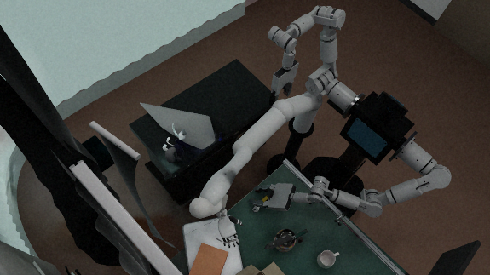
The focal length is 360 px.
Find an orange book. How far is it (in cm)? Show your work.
Position in the image: (207, 272)
Edges: (192, 264), (220, 274)
Size in the image = sqrt((220 - 192)^2 + (274 - 264)^2) = 30 px
True size: about 15.9 cm
Distance from the camera = focal length * true size / size in the image = 360 * 15.9 / 30 = 190.8 cm
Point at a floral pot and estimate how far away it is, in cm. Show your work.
Position in the image: (282, 248)
Edges: (278, 250), (303, 239)
Size in the image = sqrt((303 - 278)^2 + (250 - 239)^2) = 27 px
True size: about 15.1 cm
Distance from the camera = focal length * true size / size in the image = 360 * 15.1 / 27 = 201.3 cm
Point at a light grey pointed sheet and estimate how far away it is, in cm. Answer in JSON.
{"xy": [202, 135], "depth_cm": 228.5}
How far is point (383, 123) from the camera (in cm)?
188.0
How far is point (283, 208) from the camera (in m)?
1.96
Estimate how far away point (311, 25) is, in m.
1.79
